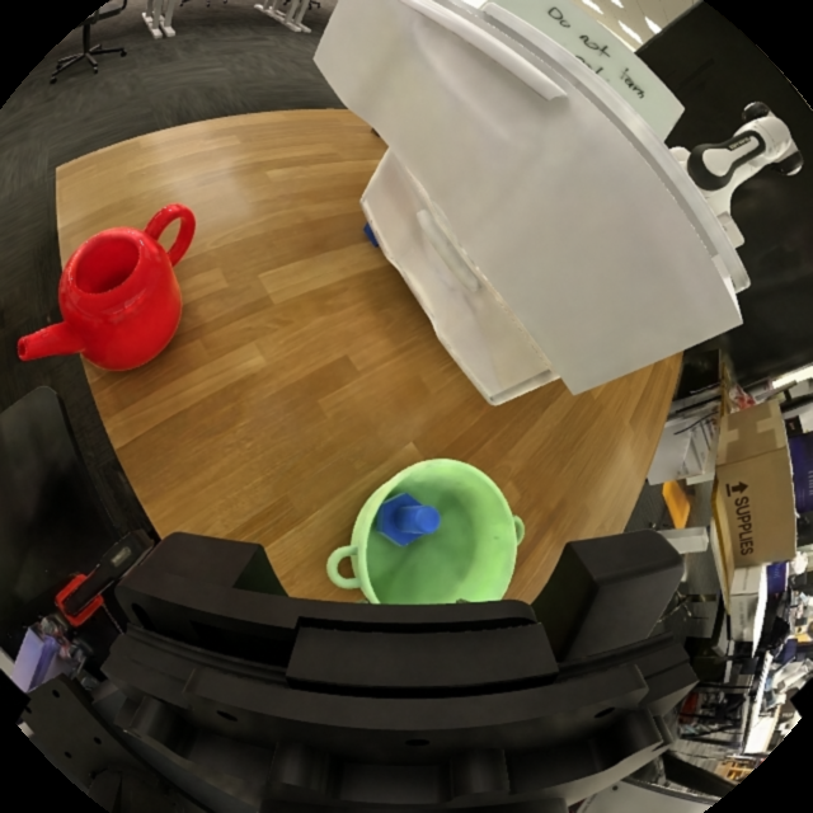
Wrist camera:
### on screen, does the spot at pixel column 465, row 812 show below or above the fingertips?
below

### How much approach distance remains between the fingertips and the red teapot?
0.076 meters

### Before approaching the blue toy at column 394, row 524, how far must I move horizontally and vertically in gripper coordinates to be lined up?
left by 0.015 meters, down by 0.054 meters

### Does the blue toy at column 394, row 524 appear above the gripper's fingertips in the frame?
yep

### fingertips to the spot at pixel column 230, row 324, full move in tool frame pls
left by 0.170 meters, up by 0.119 meters, forward by 0.191 meters

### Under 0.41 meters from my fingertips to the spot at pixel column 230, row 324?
yep

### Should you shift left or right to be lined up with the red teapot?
left

